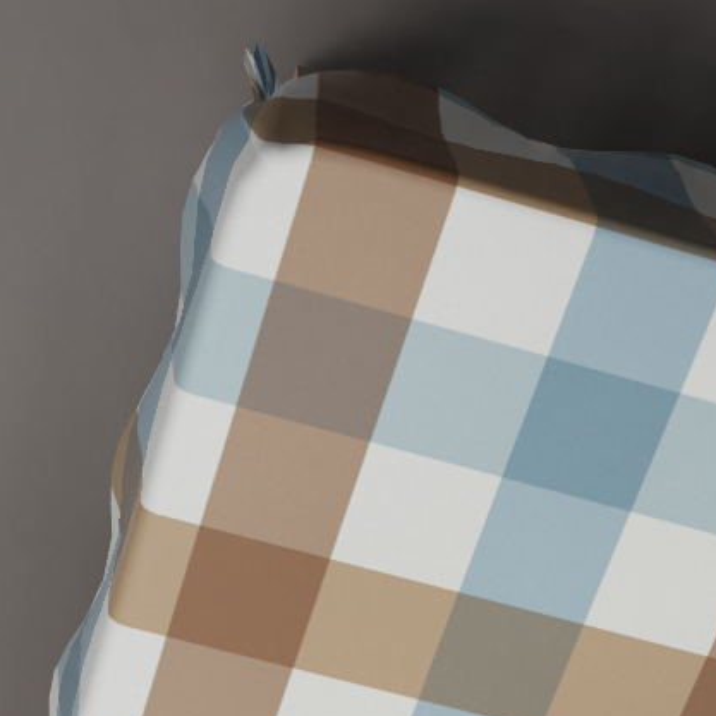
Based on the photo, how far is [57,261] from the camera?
103.2 cm

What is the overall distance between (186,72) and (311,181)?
44.9 centimetres

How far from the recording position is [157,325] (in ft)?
3.465

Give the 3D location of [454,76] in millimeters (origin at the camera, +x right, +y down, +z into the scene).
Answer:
(73, -213, 995)

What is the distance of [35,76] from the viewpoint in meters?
0.977

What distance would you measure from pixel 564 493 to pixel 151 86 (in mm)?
510

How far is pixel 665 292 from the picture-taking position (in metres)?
0.597

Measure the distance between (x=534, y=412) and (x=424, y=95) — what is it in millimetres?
178

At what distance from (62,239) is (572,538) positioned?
1.769 ft

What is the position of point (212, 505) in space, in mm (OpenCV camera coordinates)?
(-69, 69, 625)

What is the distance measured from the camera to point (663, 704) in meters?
0.678

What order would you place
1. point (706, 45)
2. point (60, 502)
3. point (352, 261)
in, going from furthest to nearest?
point (60, 502), point (706, 45), point (352, 261)

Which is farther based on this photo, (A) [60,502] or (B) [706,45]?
(A) [60,502]

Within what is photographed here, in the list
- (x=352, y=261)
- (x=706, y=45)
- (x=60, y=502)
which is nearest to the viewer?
(x=352, y=261)

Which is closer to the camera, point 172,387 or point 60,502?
point 172,387

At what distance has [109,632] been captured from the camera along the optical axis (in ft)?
2.135

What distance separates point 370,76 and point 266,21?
0.321 metres

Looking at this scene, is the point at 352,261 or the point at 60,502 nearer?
the point at 352,261

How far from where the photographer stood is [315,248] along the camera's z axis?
58.1 centimetres

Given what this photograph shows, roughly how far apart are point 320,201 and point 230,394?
0.099m

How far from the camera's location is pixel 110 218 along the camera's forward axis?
102.1cm

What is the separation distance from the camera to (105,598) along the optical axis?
0.680 metres

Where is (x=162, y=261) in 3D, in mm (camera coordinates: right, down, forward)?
(-155, -76, 1037)
